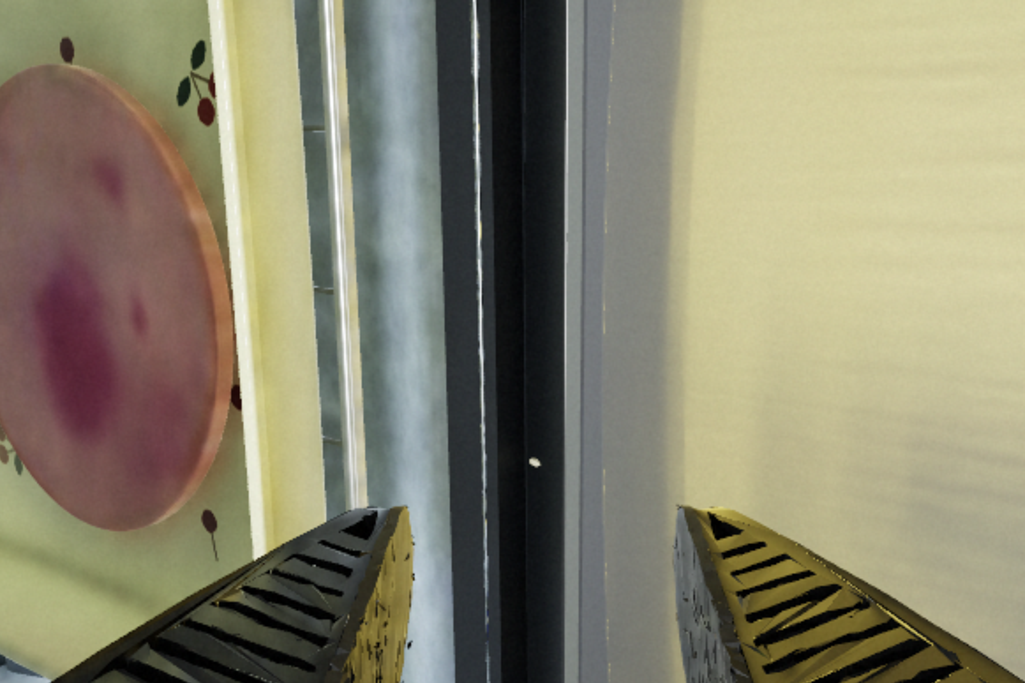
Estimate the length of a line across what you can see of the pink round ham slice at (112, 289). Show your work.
Real span: about 8.5 cm
Opposite edges: (112, 79), (112, 531)
Span in pixels = 531 - 79 = 452 px
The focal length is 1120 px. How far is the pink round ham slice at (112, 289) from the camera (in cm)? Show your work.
Distance = focal length * real span / span in pixels = 1120 * 8.5 / 452 = 21.1 cm
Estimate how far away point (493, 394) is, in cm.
18.8
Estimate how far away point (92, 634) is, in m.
0.221
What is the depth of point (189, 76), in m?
0.182
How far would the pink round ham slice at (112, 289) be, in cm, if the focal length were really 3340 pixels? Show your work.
Distance = focal length * real span / span in pixels = 3340 * 8.5 / 452 = 62.8 cm
